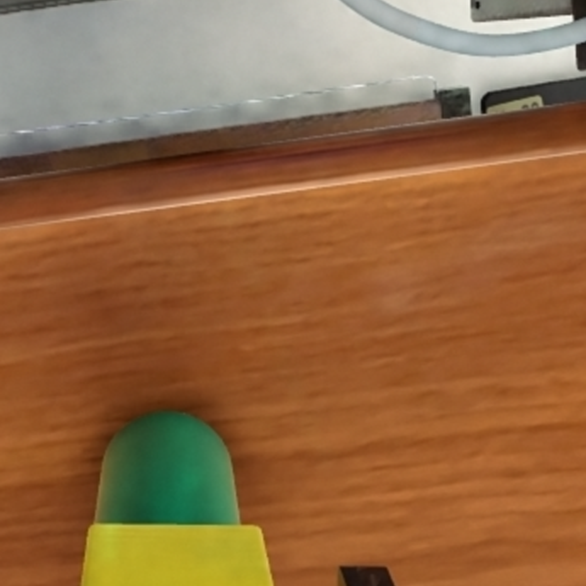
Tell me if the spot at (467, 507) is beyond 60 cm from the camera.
no
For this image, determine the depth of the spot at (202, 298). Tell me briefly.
The camera is 23.9 cm from the spot at (202, 298).
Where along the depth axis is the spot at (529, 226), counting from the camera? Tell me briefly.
Roughly 24.4 cm from the viewpoint.
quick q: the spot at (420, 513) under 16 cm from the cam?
no
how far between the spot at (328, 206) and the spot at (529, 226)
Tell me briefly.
Looks like 4.4 cm.
